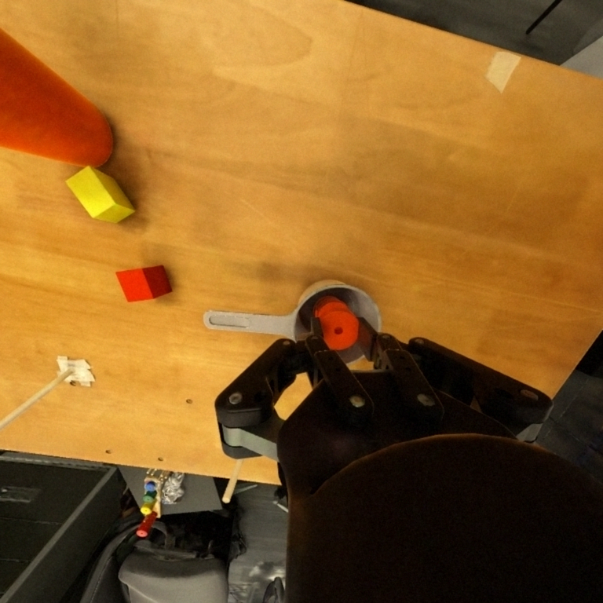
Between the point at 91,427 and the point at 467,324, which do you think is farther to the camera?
the point at 91,427

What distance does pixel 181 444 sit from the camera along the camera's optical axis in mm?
302

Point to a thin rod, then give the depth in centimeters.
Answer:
[67, 370], 25.1 centimeters

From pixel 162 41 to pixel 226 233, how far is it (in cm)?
16.2

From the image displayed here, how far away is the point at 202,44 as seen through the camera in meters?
0.166

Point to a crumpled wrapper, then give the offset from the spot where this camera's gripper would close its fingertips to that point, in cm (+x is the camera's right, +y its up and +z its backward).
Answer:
(176, 491), offset (-46.5, -63.6, -48.5)

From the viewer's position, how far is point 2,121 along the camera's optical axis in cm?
11.9

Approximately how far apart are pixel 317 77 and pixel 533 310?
361 mm

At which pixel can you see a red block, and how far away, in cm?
(157, 286), 20.6 cm

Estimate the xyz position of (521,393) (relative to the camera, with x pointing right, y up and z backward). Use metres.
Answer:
(0.091, -0.038, -0.078)

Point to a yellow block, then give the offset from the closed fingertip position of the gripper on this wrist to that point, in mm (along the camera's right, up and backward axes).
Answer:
(90, 192), offset (-224, 122, -2)

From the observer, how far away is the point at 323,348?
112mm

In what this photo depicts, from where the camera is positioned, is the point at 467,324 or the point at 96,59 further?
the point at 467,324

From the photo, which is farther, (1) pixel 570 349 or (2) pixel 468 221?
(1) pixel 570 349

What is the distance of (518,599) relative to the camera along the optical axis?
0.021 metres

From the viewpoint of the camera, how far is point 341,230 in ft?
0.695

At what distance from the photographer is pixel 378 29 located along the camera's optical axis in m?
0.165

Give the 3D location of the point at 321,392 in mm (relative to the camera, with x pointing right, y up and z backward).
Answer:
(9, -39, -83)

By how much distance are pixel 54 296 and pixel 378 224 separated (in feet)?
1.291

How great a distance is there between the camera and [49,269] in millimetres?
221

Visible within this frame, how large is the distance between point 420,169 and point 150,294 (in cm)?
30.7
